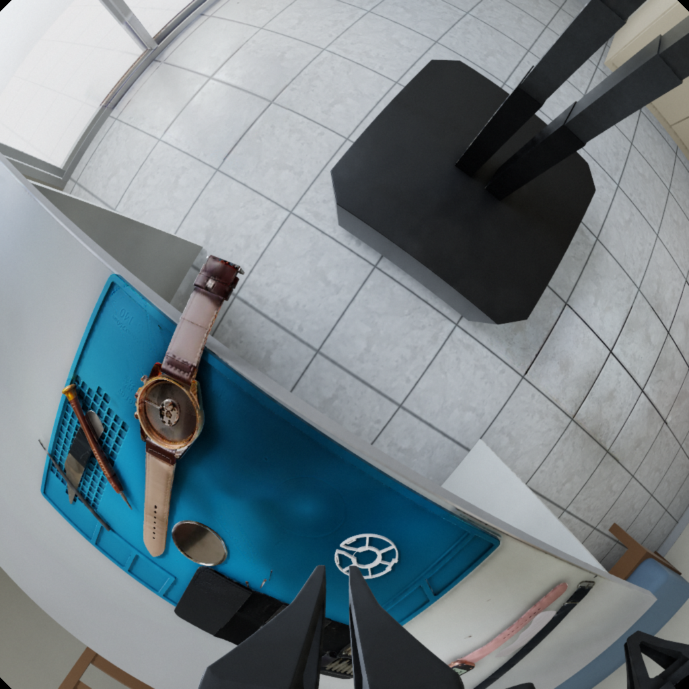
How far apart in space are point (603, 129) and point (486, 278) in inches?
18.04

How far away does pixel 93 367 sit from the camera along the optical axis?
19.4cm

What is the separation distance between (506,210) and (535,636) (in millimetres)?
851

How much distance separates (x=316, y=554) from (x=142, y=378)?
17.4cm

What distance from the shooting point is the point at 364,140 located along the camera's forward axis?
697mm

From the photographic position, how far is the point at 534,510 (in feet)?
2.036

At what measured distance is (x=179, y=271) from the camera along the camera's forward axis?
0.930 metres

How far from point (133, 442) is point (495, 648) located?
0.414 meters

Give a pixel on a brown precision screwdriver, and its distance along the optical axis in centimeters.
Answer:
(109, 475), 19.5 centimeters

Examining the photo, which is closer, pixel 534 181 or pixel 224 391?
pixel 224 391

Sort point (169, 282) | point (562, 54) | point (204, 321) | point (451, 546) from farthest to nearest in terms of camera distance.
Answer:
point (169, 282), point (562, 54), point (451, 546), point (204, 321)

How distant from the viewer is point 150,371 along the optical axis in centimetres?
19.4

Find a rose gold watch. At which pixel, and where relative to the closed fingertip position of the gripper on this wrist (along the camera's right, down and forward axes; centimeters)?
(182, 420), offset (-10.2, -4.5, 8.1)

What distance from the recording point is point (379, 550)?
0.679ft

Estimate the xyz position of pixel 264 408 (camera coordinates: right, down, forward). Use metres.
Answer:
(-0.049, 0.039, 0.196)

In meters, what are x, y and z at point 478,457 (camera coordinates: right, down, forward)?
(0.437, 0.369, 0.978)

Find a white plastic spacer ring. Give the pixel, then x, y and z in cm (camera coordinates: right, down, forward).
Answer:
(379, 556), at (2.6, 15.4, 20.6)

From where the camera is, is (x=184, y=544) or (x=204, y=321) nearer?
(x=204, y=321)

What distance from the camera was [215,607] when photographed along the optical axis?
21.3 cm

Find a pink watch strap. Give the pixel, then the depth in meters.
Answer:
[552, 594], 0.215 meters

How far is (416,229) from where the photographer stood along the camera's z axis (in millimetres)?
722
